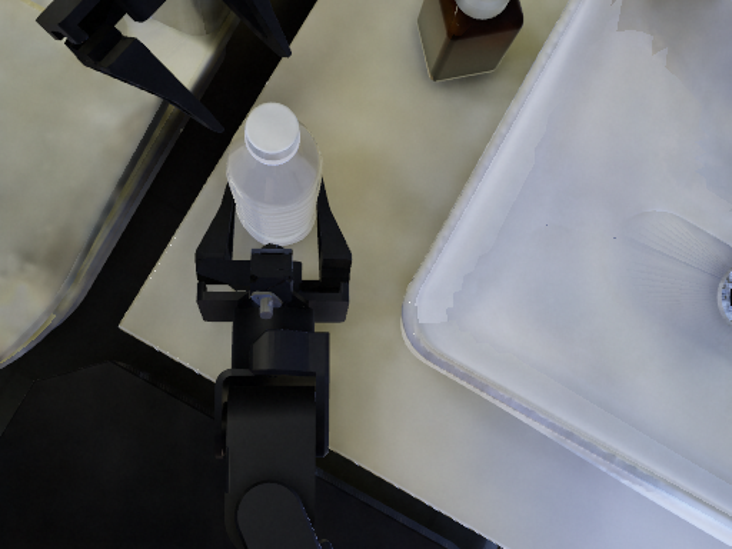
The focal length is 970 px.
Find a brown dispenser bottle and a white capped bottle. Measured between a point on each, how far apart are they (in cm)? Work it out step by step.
Brown dispenser bottle: pixel (453, 49), depth: about 71.7 cm
White capped bottle: pixel (278, 140), depth: about 54.5 cm
Difference in the image plane: about 14.6 cm
Depth difference = 71.7 - 54.5 = 17.2 cm
Distance = sqrt(difference in the image plane^2 + depth difference^2) = sqrt(14.6^2 + 17.2^2) = 22.6 cm
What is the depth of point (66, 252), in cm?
95.8
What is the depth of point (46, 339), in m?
1.340
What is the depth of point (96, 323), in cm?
134.8
